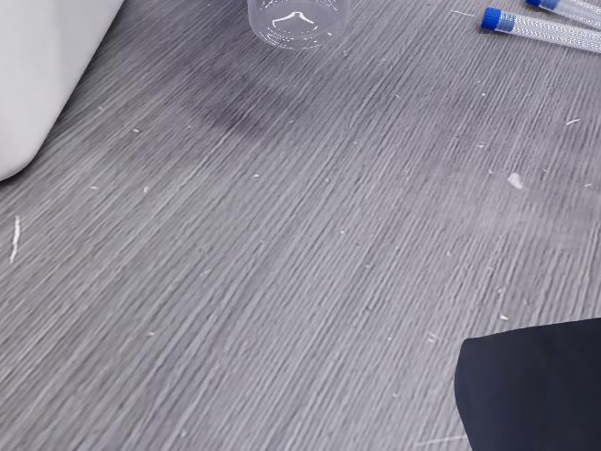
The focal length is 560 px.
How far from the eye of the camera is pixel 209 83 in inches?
12.58

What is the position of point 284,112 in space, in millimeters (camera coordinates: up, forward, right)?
(63, 309, -9)

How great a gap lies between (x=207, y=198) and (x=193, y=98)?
0.244ft

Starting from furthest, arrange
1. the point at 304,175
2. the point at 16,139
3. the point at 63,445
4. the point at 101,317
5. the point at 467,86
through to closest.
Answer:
the point at 467,86 → the point at 304,175 → the point at 16,139 → the point at 101,317 → the point at 63,445

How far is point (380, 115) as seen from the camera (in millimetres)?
312

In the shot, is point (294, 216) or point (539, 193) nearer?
point (294, 216)

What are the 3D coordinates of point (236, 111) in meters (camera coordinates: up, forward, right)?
(0.063, 0.307, -0.035)

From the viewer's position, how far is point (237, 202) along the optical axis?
266 millimetres

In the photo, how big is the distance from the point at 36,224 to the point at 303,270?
0.12 meters

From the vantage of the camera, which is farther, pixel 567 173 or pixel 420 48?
pixel 420 48

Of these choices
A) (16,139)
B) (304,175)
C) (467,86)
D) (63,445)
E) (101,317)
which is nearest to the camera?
(63,445)

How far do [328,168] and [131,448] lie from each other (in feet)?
0.52

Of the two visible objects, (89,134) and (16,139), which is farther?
(89,134)

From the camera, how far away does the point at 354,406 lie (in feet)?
0.69

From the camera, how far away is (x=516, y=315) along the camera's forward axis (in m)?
0.24

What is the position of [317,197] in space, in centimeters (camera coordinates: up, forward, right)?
(1.4, 27.2, 0.8)

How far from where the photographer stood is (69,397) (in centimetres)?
20.3

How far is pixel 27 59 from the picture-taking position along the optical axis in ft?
0.80

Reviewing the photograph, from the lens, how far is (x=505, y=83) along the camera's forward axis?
0.34 m

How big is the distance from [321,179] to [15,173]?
14.7 centimetres

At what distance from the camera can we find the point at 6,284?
0.23 m

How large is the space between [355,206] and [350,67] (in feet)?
0.36

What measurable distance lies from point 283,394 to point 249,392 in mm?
13
